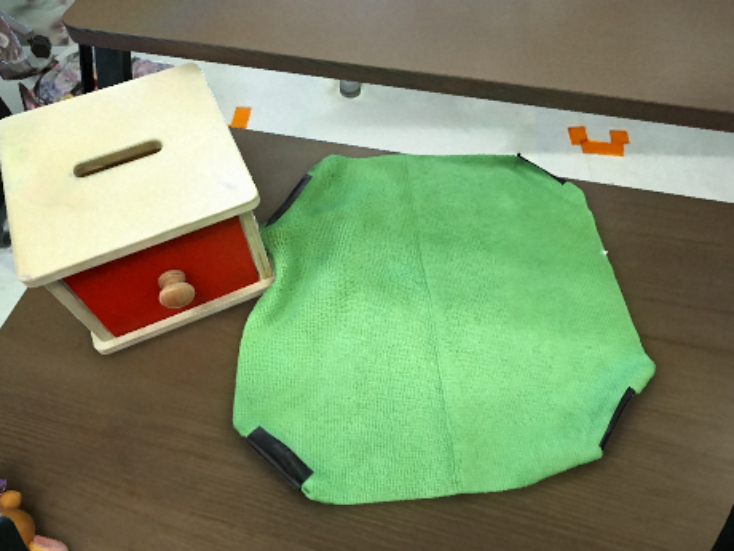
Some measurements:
Of the wooden box at (150, 147) and the green cloth at (417, 264), the one sitting further away is the green cloth.
In camera coordinates, pixel (369, 187) has a depth of 18.7 inches.
Between pixel (380, 104) and pixel (174, 265), the one closer to the camera is pixel (174, 265).
From the viewpoint of this photo, pixel (69, 532) is 13.1 inches away.
The photo places pixel (243, 118) at a depth of 62.5 inches.
The distance between the camera and pixel (417, 202) comes out to 18.3 inches.
The scene depth at pixel (587, 288) is 16.4 inches.
